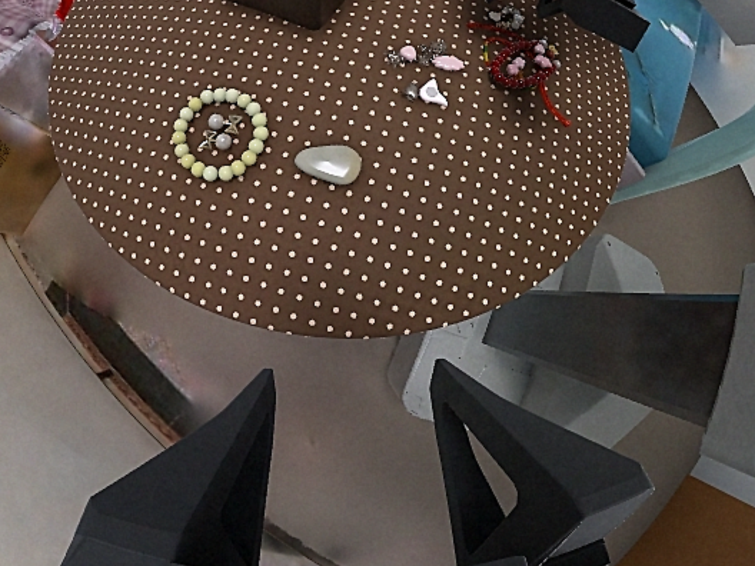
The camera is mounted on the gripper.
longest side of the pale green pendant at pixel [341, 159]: 4.2 centimetres
